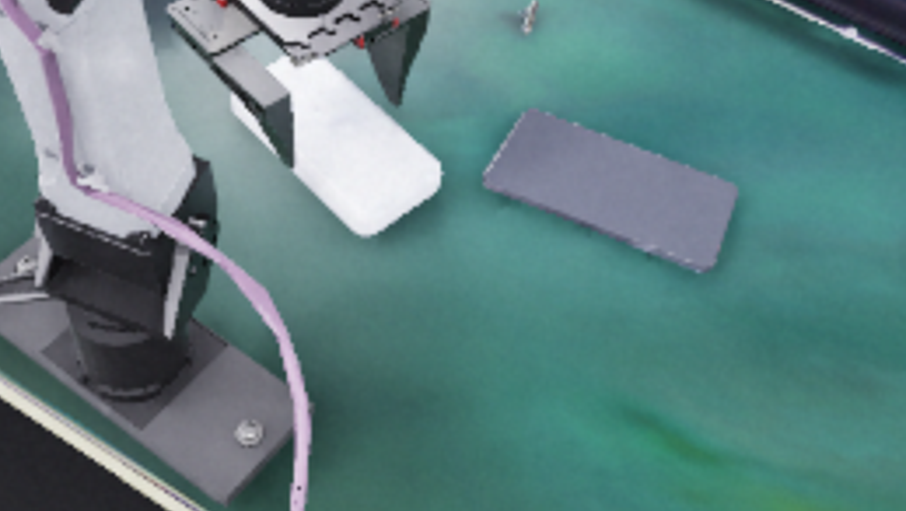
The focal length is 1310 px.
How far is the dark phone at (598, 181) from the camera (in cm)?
91.0
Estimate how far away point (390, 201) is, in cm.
85.6
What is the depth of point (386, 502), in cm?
75.4
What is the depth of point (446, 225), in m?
0.881
